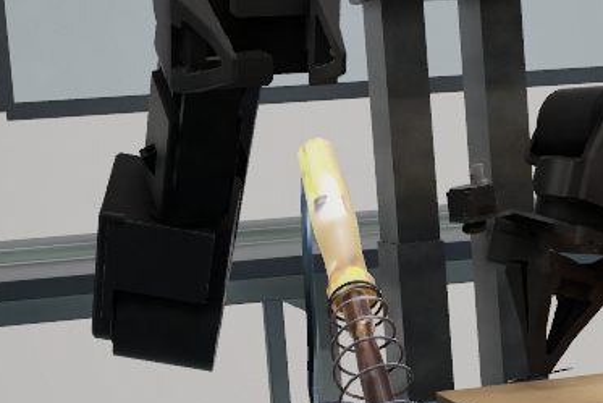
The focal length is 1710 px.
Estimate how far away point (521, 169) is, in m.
1.605
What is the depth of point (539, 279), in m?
1.185
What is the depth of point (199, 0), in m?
1.104
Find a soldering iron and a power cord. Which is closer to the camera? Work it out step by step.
Soldering iron: pixel (330, 183), depth ≈ 103.5 cm
Power cord: pixel (309, 309), depth ≈ 117.6 cm
Comparison: 103.5 < 117.6
Closer to the camera: soldering iron
